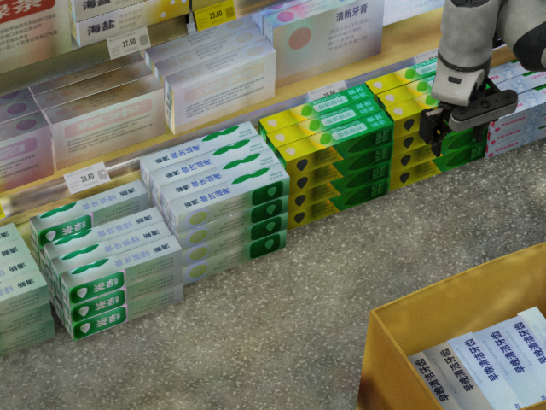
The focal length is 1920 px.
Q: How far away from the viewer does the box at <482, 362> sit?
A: The box at <482, 362> sits about 3.29 m away.
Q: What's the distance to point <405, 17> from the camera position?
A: It's 3.85 m away.
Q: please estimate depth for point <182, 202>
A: The depth is 3.45 m.
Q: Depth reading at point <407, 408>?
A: Approximately 3.16 m.
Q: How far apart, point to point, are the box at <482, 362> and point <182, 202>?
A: Estimated: 0.61 m.
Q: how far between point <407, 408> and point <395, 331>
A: approx 0.16 m
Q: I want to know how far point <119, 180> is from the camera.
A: About 3.56 m from the camera.
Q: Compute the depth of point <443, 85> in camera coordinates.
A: Depth: 3.10 m.
